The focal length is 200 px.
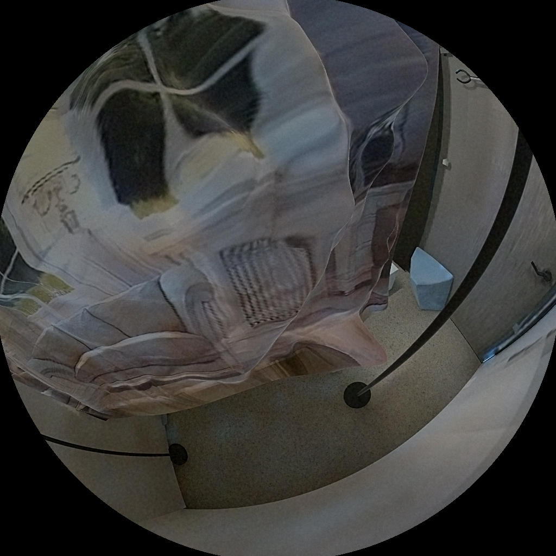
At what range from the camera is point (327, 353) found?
58.9 cm

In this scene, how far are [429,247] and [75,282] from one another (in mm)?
1972

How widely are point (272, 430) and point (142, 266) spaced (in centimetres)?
137.3

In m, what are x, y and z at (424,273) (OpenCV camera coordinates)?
(1.112, -0.031, 1.198)

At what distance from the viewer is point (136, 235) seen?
18.9cm

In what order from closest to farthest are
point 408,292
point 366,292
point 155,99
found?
point 155,99 < point 366,292 < point 408,292

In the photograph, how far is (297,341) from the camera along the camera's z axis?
1.855 feet

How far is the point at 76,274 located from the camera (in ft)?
0.54

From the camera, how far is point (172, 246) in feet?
0.74

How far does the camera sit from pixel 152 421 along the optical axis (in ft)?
3.41

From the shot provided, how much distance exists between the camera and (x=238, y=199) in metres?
0.21

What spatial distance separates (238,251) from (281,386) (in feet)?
4.29

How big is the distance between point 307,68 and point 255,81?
2.13 inches

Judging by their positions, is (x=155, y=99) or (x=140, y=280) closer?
(x=155, y=99)

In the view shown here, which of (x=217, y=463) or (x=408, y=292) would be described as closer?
(x=217, y=463)

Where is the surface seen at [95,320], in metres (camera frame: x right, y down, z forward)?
(-0.381, 0.089, 0.274)

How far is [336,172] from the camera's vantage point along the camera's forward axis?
0.666ft
